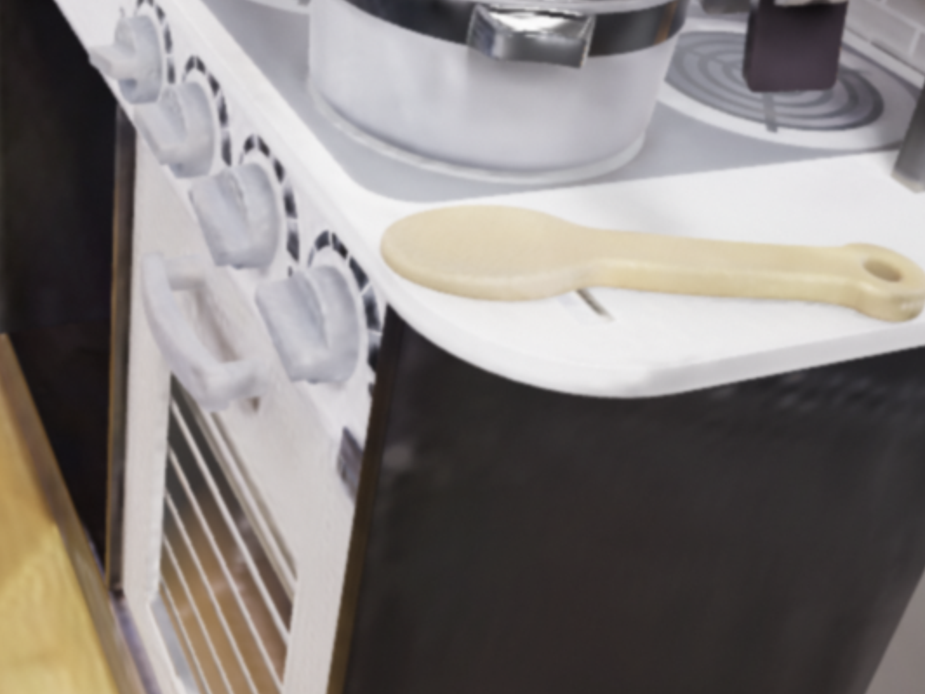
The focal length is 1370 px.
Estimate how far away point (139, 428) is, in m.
0.744
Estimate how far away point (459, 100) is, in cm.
41.5
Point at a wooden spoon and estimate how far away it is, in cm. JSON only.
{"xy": [546, 261], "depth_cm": 37.4}
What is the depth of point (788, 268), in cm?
38.6
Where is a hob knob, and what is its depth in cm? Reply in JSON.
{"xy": [249, 216], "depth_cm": 48.8}
